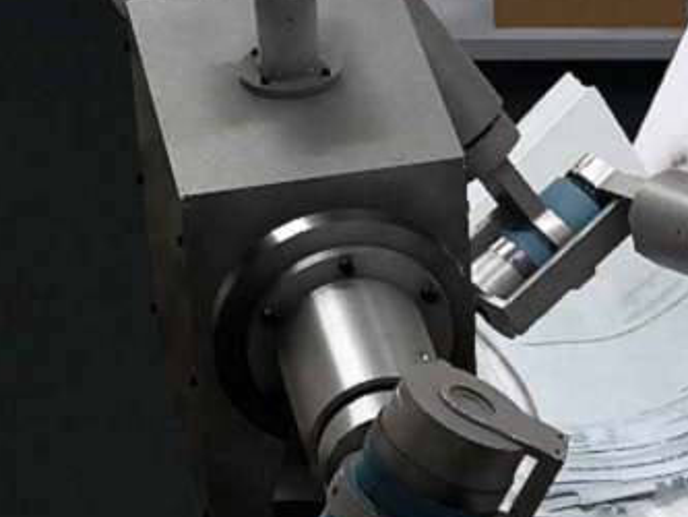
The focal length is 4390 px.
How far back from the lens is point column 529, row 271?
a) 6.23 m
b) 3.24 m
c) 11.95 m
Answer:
b) 3.24 m
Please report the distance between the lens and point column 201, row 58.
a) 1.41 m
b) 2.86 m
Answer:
b) 2.86 m
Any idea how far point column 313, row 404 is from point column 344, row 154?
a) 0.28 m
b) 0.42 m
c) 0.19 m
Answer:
c) 0.19 m
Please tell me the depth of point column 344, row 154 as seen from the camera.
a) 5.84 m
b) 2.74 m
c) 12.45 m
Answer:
b) 2.74 m
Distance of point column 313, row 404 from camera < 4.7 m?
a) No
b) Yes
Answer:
b) Yes
